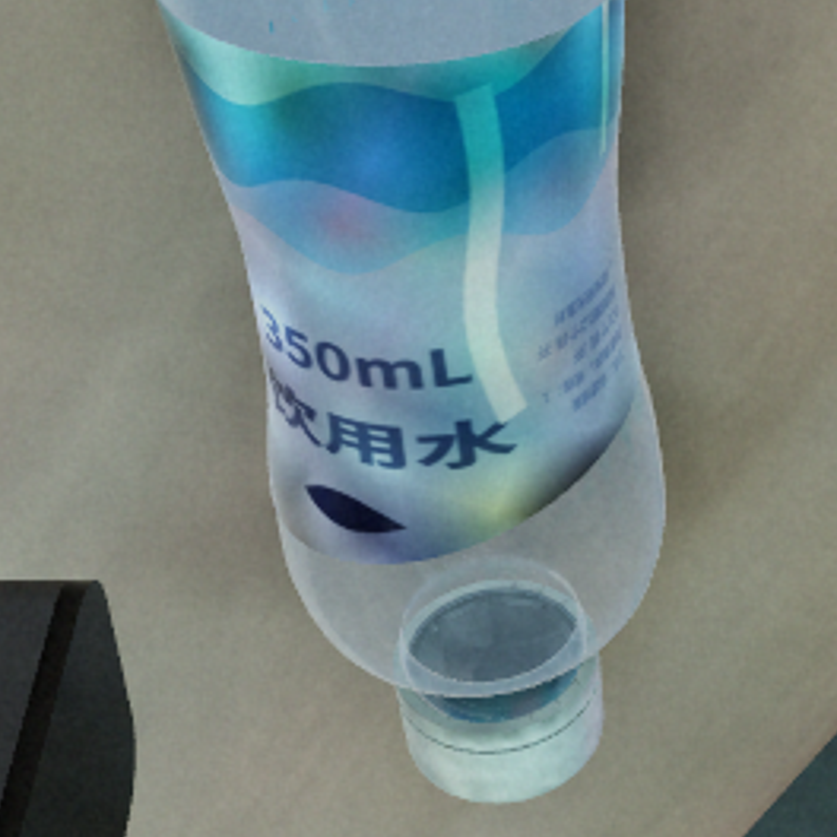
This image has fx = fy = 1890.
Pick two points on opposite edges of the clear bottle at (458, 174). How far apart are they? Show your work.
Real size ≈ 4.8 cm
Endpoints: (228, 208), (618, 152)
Size in the image = √((618 - 228)² + (208 - 152)²) = 394 px
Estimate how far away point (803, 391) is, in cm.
30.9
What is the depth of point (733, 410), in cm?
30.9
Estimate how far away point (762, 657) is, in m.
0.339
